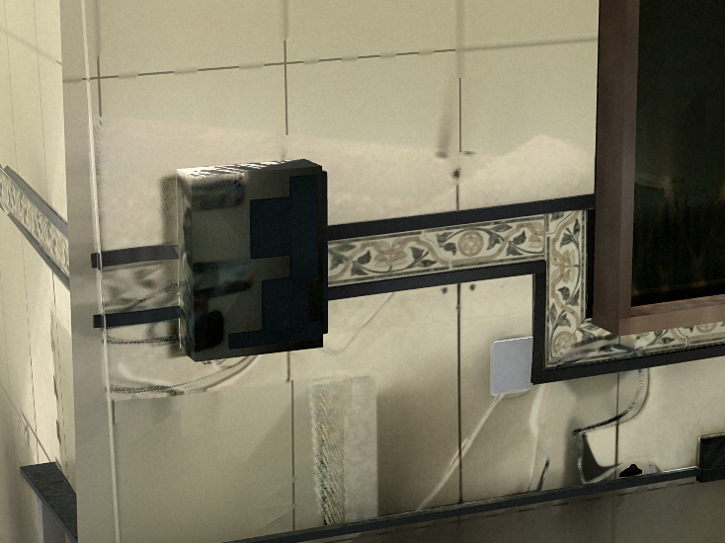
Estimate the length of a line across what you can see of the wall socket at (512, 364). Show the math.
True span ≈ 10.4 cm
Opposite edges: (512, 338), (512, 390)
Apparent span = 390 - 338 = 52 px
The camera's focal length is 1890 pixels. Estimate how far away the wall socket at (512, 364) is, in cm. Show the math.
Distance = focal length * true span / apparent span = 1890 * 10.4 / 52 = 378.0 cm
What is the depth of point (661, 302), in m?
3.651
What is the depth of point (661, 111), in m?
3.569
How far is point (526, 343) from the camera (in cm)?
361.4
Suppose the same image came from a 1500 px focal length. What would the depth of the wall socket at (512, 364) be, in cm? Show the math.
Distance = focal length * true span / apparent span = 1500 * 10.4 / 52 = 300.0 cm
